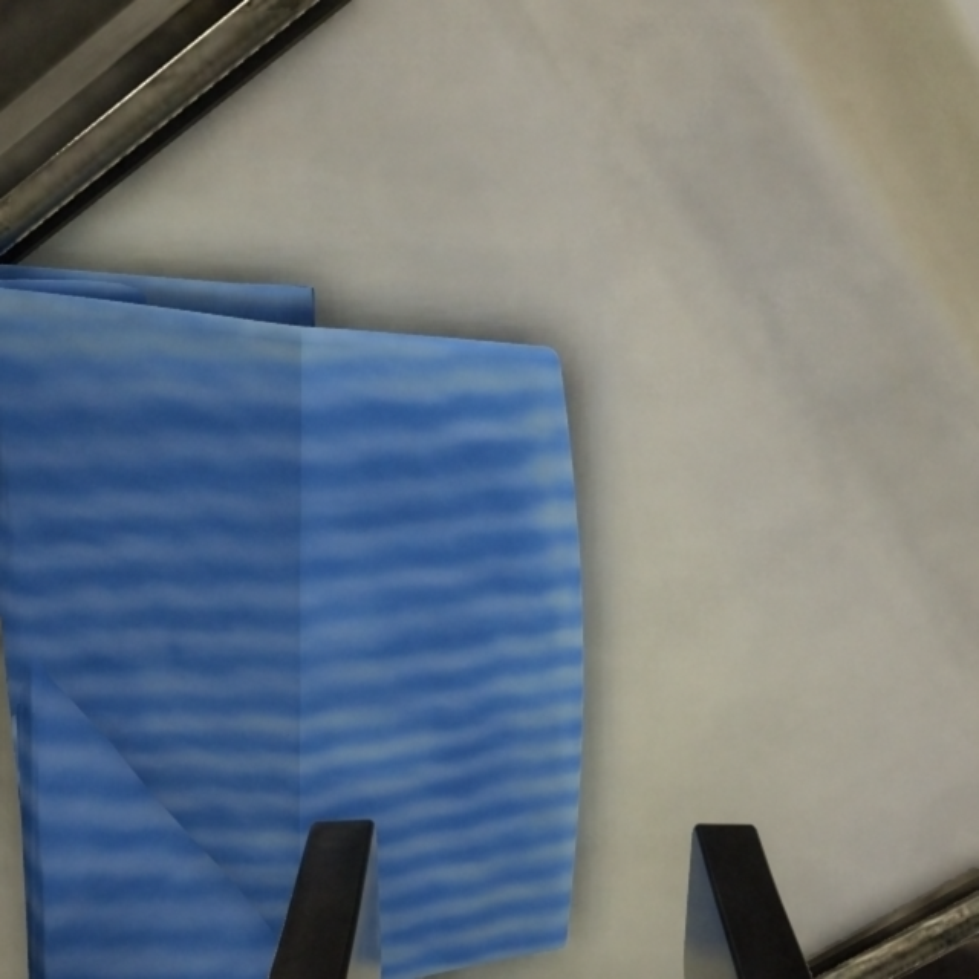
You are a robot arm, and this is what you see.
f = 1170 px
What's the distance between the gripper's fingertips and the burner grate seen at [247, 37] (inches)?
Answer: 4.5
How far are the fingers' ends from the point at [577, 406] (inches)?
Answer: 2.8
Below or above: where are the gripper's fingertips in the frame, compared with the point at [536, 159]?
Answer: below
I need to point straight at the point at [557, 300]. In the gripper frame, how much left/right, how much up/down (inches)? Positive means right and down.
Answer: [0.2, -2.3]
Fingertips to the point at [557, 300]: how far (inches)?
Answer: 3.2
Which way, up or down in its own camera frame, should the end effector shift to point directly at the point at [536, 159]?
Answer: up
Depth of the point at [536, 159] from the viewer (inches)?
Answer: 6.5
